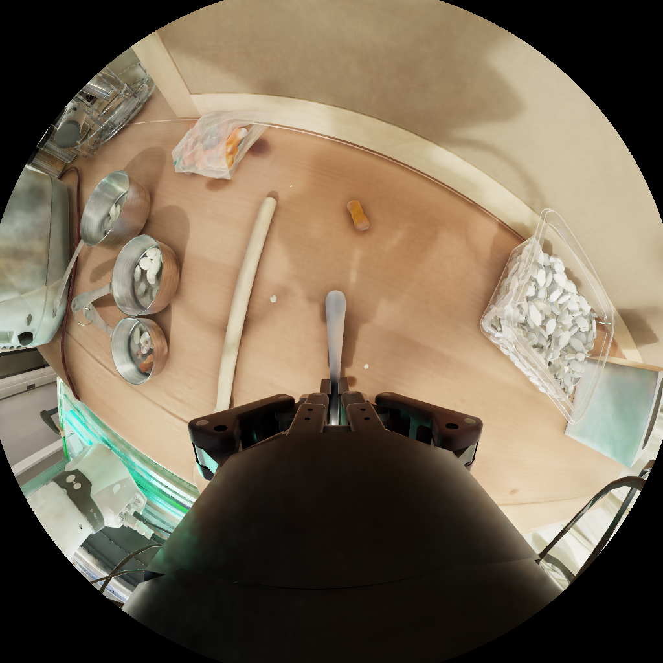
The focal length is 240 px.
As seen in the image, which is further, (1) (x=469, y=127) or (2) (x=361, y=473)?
(1) (x=469, y=127)

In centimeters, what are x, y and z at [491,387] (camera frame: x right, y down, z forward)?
(16.0, 5.6, 19.9)

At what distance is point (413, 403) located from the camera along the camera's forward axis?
110 millimetres

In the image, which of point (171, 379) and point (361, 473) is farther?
point (171, 379)

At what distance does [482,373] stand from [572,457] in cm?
31.1

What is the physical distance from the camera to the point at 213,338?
0.189m

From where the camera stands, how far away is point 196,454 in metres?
0.086

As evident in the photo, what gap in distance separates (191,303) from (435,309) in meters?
0.212

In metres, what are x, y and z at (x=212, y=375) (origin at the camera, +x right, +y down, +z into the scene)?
(-0.105, 0.039, 0.191)

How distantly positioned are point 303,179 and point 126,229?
179mm

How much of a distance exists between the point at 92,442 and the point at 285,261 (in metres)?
0.578

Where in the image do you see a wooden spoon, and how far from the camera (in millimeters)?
[261, 235], 176 millimeters

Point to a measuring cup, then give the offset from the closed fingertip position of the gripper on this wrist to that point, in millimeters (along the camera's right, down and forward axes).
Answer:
(163, 296), offset (-144, -74, -7)

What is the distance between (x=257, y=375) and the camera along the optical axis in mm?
192

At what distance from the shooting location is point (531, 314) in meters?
0.152

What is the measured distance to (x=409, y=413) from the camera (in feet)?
0.352

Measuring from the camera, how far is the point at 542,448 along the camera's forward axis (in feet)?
0.686

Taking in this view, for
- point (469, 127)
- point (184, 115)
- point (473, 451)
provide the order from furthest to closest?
point (184, 115) > point (469, 127) > point (473, 451)

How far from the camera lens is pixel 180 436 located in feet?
0.638
